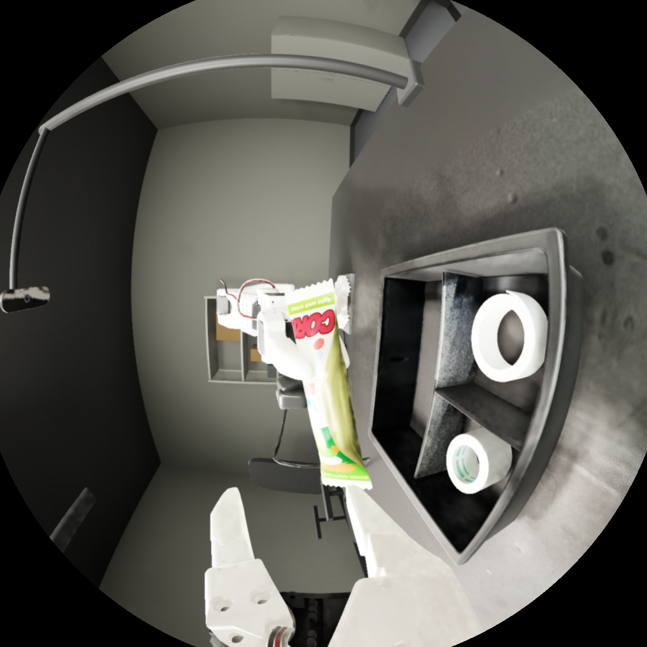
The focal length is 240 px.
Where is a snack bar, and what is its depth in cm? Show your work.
Pixel: (337, 441)
Edge pixels: (304, 392), (348, 384)
Size in the image = sqrt((348 - 304)^2 + (392 - 384)^2) = 45 px
Actual size ≈ 3.0 cm
Distance from the camera = focal length * actual size / size in the image = 240 * 3.0 / 45 = 16.0 cm
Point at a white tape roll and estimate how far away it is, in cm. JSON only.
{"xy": [488, 354], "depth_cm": 11.8}
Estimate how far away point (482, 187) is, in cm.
12.8
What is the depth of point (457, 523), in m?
0.094
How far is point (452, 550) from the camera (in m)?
0.077
